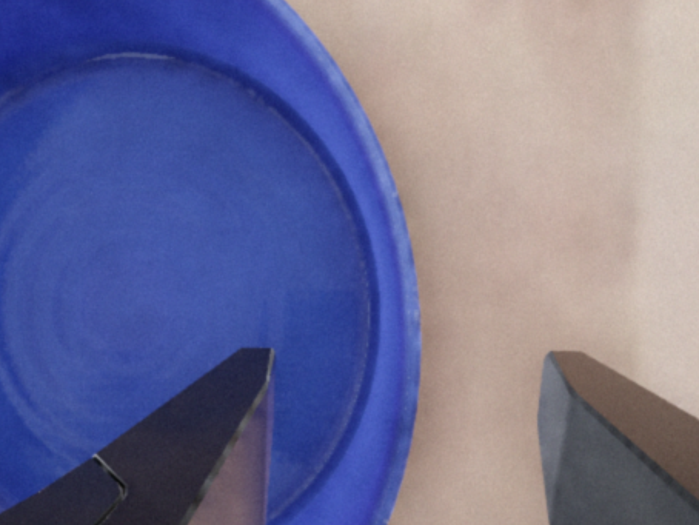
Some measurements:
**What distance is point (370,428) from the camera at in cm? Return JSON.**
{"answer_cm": 13}

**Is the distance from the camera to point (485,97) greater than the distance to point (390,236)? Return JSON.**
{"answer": true}

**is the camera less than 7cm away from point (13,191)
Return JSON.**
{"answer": false}

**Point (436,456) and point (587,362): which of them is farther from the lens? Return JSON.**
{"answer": "point (436,456)"}

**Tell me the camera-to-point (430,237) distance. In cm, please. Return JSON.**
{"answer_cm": 16}

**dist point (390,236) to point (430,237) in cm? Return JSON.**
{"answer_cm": 5}

